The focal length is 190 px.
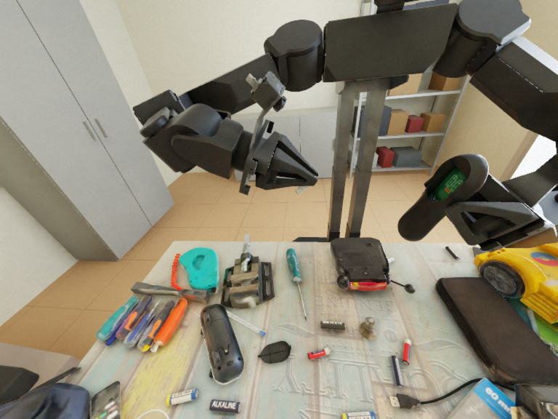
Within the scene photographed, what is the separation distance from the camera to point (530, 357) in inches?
12.56

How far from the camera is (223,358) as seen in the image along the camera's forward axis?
345 mm

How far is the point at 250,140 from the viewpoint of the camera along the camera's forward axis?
0.254 metres

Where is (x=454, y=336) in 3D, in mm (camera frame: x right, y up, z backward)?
(344, -248, -379)

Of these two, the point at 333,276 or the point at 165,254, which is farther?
the point at 165,254

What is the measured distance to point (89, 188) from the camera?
4.791 feet

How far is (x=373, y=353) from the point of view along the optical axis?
367mm

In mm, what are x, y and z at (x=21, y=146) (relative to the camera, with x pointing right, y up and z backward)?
(-1504, 367, -1129)

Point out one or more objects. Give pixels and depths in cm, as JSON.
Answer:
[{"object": "black pouch", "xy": [484, 324], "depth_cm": 36.3}, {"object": "black remote control", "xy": [446, 185], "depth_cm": 23.6}]

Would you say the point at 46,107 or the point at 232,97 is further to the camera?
the point at 46,107

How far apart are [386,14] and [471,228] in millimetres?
470

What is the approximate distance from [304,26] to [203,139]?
453 mm

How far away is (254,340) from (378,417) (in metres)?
0.236

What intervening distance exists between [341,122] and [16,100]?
178.4 cm

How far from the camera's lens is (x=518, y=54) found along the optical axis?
0.388m

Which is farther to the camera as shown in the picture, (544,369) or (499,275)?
(499,275)

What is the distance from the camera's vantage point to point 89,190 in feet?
4.774

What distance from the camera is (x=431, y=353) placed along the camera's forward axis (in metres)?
0.359
